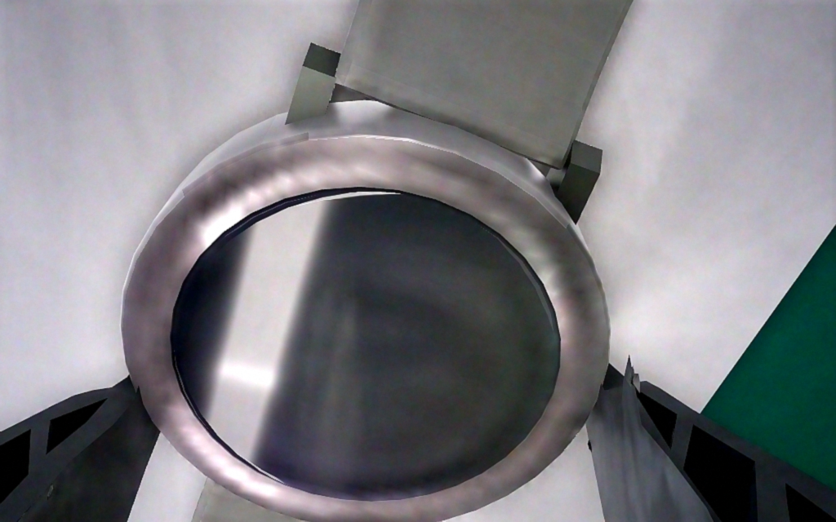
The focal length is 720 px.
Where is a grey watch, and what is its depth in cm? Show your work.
Location: (430, 320)
Endpoints: (131, 261), (593, 261)
Span in the image = 593 - 131 = 462 px
Physical span ≈ 4.1 cm
Distance from the camera = focal length * physical span / span in the image = 720 * 4.1 / 462 = 6.4 cm
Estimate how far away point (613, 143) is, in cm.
7.2
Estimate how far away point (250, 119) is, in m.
0.071
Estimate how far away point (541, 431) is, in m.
0.073
